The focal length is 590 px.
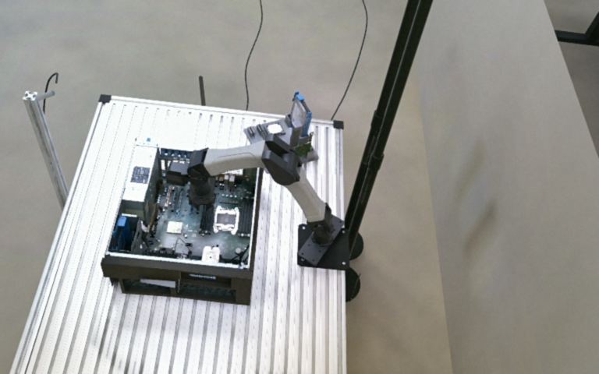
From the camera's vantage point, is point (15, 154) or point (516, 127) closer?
point (516, 127)

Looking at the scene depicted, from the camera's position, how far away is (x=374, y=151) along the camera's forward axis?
1908mm

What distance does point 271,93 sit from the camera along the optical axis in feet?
10.730

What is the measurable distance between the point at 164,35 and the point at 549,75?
2288 millimetres

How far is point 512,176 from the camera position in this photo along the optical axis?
81.40 inches

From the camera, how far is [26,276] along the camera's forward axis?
2462mm

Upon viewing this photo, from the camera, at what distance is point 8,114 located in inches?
116.58

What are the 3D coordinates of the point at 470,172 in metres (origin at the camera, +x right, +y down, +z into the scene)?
(0.710, -0.060, 2.467)

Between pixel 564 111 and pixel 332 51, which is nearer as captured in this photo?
pixel 564 111

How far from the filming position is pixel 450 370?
244.6 cm

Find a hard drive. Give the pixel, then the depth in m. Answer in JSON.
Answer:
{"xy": [303, 110], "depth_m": 2.103}

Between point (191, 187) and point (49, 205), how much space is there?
115.8cm

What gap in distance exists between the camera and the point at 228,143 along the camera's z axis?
7.117 ft

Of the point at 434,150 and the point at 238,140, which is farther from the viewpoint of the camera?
the point at 434,150

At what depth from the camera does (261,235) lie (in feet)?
6.385

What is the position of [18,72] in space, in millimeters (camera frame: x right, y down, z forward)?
(-1483, -607, 3138)

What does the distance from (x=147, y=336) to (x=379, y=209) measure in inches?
58.11

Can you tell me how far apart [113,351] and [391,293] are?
4.378 feet
